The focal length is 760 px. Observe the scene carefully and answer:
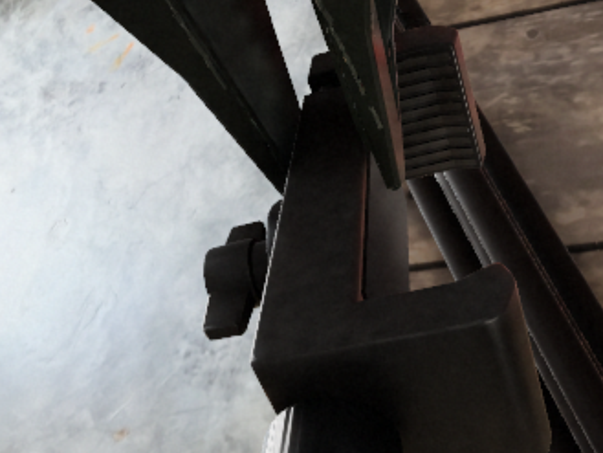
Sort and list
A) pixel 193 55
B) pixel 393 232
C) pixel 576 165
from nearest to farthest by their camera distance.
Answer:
pixel 193 55
pixel 393 232
pixel 576 165

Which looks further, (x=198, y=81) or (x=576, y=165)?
(x=576, y=165)

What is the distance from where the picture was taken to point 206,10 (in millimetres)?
112

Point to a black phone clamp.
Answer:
(330, 353)

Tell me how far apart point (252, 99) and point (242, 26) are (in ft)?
0.048

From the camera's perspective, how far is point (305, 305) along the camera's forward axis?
0.097 m

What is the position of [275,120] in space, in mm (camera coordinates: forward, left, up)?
(130, 4, 18)

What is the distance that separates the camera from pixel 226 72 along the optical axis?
0.374ft

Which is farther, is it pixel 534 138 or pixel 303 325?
pixel 534 138

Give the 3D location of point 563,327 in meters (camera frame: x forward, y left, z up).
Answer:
(0.275, -0.096, -0.037)

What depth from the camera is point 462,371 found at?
9.0 cm

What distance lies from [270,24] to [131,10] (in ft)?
0.143

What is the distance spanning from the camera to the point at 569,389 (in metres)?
0.266

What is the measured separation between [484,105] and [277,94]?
0.271m

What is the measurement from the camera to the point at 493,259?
299 millimetres

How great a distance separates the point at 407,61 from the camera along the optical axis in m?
0.151

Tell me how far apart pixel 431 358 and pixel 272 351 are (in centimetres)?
1.9

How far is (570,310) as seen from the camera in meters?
0.307
